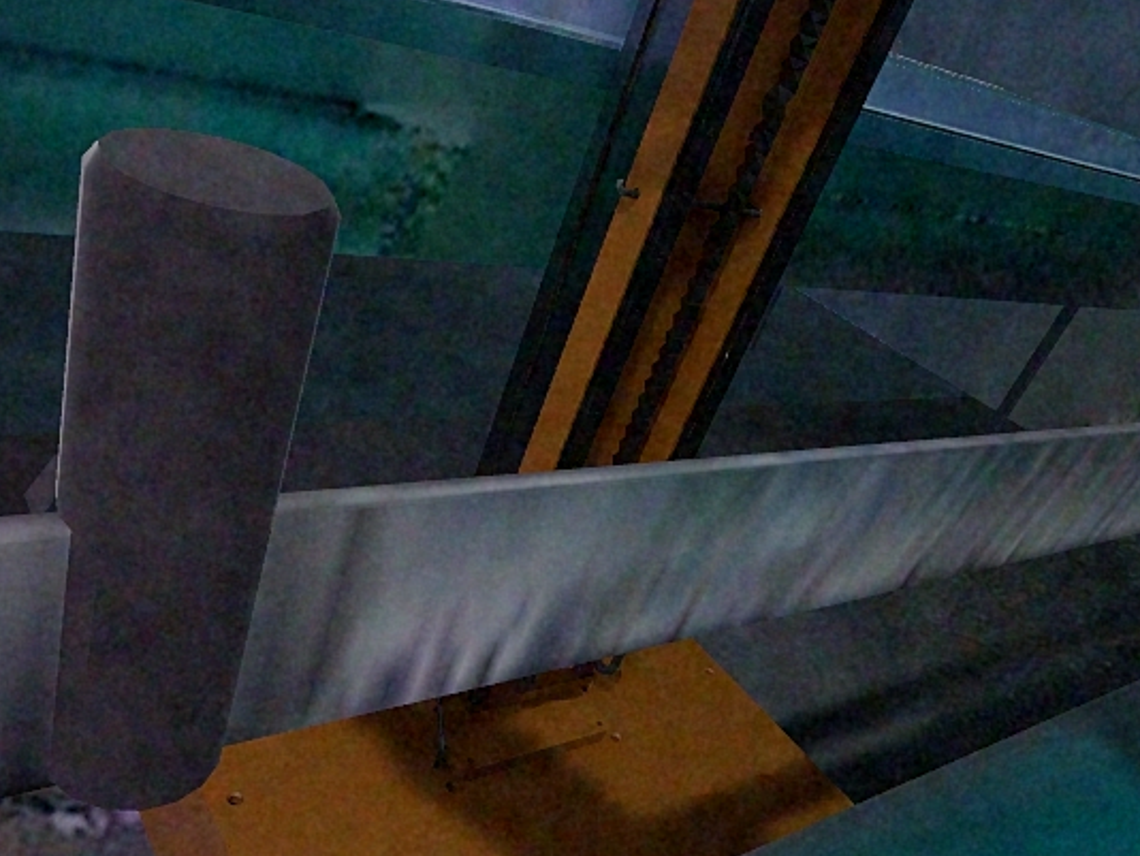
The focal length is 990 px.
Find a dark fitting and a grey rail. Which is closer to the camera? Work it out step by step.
Dark fitting: pixel (191, 460), depth ≈ 8.2 cm
Grey rail: pixel (396, 590), depth ≈ 11.8 cm
Depths: 8.2 < 11.8
Closer: dark fitting
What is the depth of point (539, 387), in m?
0.775
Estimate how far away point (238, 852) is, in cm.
71.7
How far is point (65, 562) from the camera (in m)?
0.091
